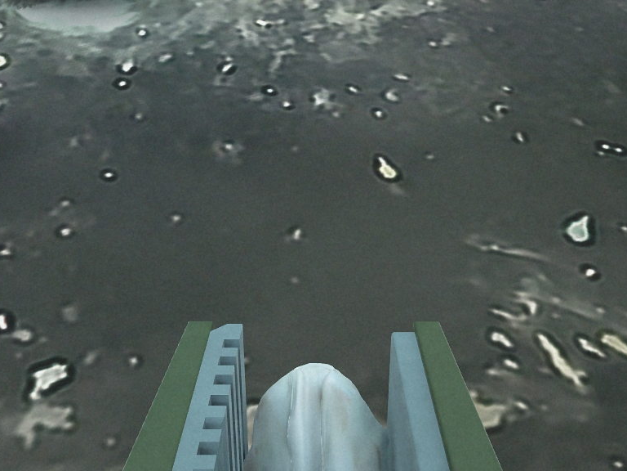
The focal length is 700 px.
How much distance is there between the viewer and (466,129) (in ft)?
0.800

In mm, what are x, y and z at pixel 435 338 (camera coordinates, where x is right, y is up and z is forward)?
(16, -13, 89)

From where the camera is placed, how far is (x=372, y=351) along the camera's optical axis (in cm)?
19.9

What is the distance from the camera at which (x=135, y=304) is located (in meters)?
0.211

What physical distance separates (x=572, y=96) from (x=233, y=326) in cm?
19.8

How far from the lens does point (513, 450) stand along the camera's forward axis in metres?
0.181

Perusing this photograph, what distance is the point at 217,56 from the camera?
0.887ft

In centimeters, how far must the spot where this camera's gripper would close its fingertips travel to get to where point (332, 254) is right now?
12.1

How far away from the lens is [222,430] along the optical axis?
75 millimetres

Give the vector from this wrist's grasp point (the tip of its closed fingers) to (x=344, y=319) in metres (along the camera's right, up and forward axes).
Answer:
(0.009, -0.002, 0.107)

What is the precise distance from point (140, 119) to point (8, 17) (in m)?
0.087

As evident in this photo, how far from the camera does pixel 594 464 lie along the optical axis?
0.178 metres

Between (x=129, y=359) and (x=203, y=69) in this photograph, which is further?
(x=203, y=69)

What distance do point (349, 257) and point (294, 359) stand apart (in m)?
0.038

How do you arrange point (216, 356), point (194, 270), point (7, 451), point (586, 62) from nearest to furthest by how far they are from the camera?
point (216, 356) → point (7, 451) → point (194, 270) → point (586, 62)

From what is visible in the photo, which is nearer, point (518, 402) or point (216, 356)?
point (216, 356)

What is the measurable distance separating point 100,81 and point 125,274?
0.089 metres

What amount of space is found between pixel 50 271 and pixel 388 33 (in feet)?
0.504

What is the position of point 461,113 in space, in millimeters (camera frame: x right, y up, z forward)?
(53, 43, 248)

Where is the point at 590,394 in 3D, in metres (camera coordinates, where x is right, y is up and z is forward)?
(0.075, -0.043, 0.189)

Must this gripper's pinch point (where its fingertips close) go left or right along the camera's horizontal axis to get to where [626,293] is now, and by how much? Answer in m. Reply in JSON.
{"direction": "right", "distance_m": 0.092}

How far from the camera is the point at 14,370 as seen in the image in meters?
0.201

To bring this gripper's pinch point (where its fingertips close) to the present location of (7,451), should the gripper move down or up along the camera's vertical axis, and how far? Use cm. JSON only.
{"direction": "down", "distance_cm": 3.5}

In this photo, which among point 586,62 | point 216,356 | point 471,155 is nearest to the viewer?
point 216,356

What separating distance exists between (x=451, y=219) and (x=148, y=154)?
10.6 cm

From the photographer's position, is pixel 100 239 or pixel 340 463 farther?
pixel 100 239

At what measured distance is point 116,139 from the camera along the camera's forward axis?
0.816 ft
